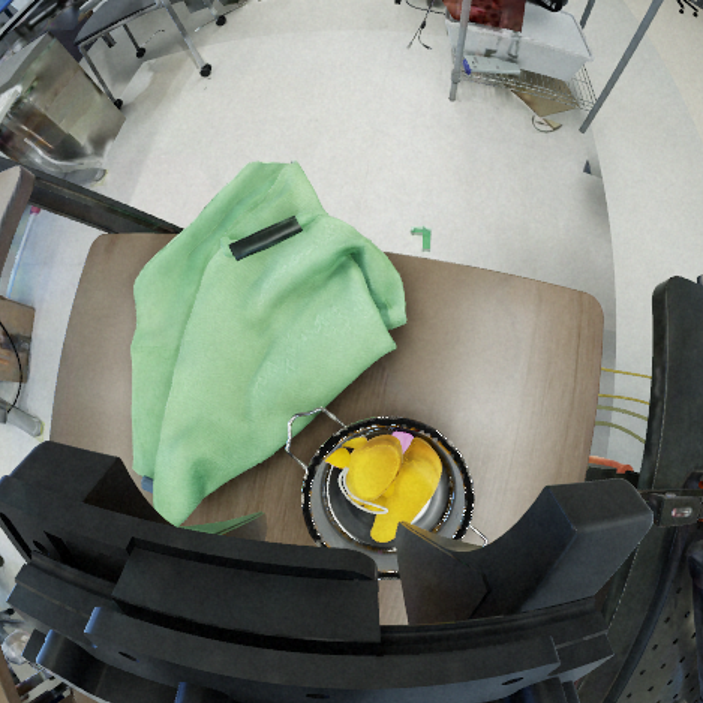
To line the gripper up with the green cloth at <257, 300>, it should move 2.1 inches to the left and 2.7 inches up.
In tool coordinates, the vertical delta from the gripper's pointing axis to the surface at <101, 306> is 2.4 inches up.
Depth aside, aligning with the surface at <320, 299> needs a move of 0.5 inches to the left and 2.7 inches up.
